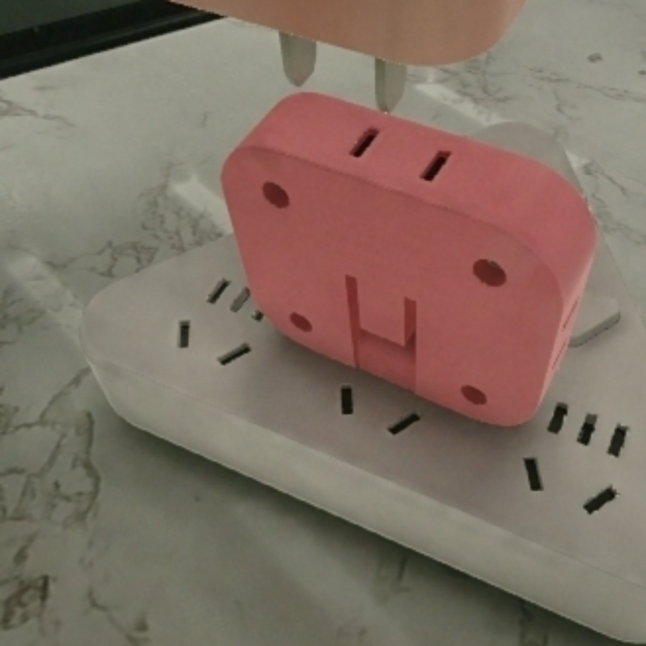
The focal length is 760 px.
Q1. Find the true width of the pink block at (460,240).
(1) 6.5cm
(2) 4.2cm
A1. (1)

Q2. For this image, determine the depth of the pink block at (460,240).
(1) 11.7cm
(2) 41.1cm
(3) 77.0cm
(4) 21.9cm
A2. (1)

